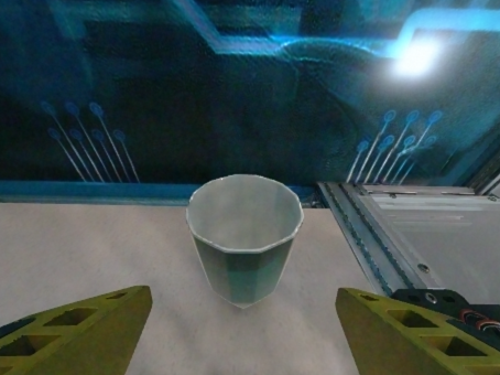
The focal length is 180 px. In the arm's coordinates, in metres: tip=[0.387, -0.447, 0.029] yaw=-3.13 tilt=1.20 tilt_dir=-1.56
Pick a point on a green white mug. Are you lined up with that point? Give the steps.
Green white mug: at (259, 242)
Going straight down, the gripper lands at: (242, 346)
Offset right in the image ≈ 0.018 m
Offset up in the image ≈ 0.090 m
Image right, in the arm's axes = (cos(yaw), sin(yaw)) = (cos(-3.13), sin(-3.13)) = (-1.000, -0.012)
Image up, in the arm's axes = (-sin(yaw), cos(yaw)) = (0.012, -1.000)
Move = offset right × image right + offset up × image up = 0.018 × (-1.000, -0.012) + 0.090 × (0.012, -1.000) = (-0.017, -0.090) m
Target = tip + move = (0.387, -0.447) + (-0.017, -0.090) = (0.370, -0.537) m
Length of the move = √((-0.017)² + (-0.090)²) = 0.092 m
Lined up (within 0.02 m)? 0.092 ≥ 0.02, so no
